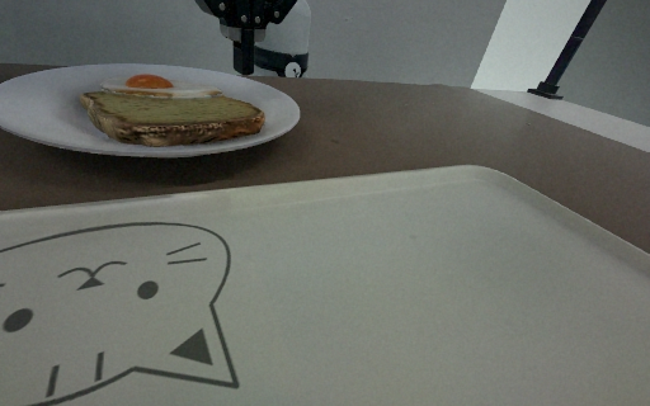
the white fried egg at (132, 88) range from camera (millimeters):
253
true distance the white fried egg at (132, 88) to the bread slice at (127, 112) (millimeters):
76
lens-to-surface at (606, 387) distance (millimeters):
122
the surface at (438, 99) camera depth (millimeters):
558
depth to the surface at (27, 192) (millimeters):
169
